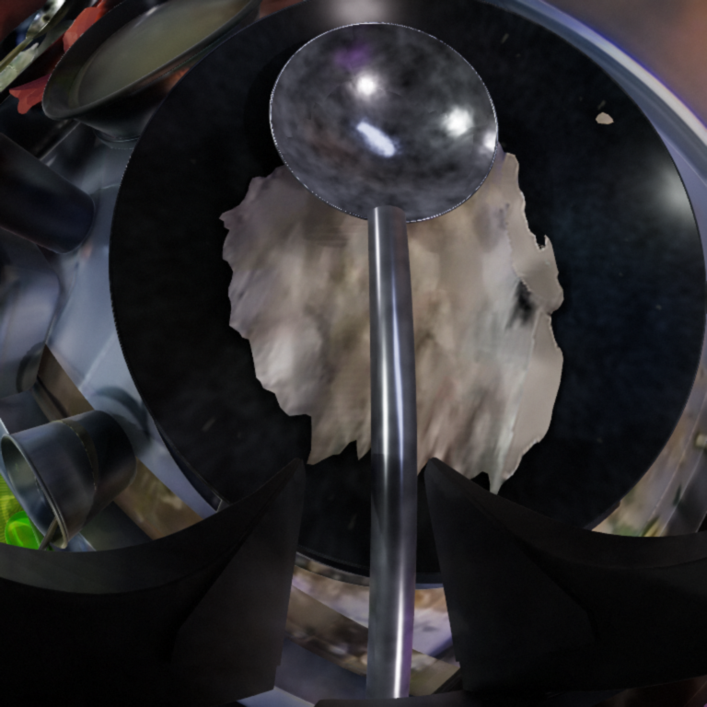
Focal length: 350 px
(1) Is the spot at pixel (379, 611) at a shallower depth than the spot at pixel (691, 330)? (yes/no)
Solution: yes
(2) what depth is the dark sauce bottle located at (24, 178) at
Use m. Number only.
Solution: 0.165
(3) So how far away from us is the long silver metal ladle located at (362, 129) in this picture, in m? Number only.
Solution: 0.181
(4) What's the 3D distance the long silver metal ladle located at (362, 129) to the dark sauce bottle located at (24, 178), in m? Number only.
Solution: 0.279
